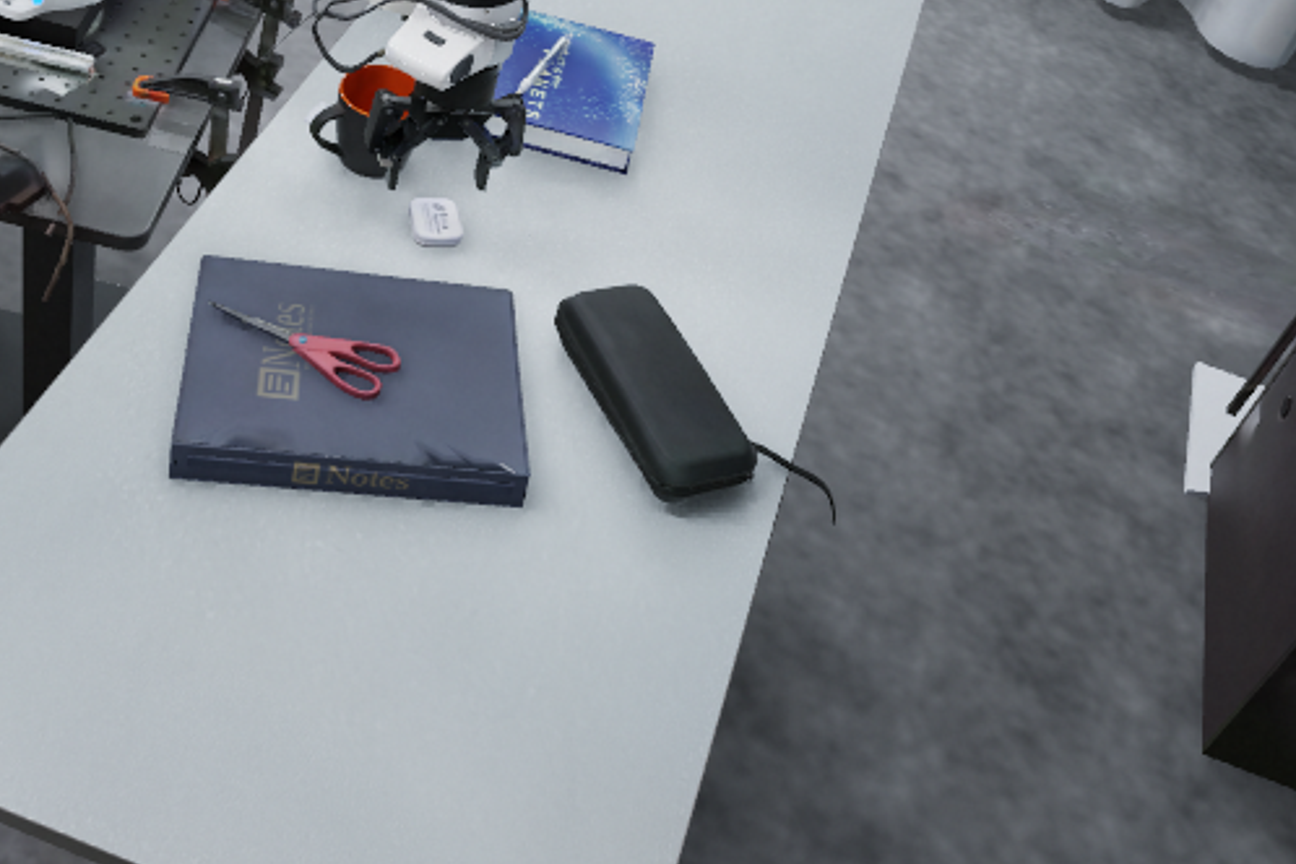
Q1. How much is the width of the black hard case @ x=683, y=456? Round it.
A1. 0.1 meters

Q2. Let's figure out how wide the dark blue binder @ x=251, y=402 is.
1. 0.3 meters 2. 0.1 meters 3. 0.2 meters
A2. 1

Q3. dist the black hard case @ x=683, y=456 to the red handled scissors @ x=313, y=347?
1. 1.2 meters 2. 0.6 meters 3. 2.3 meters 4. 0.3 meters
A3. 4

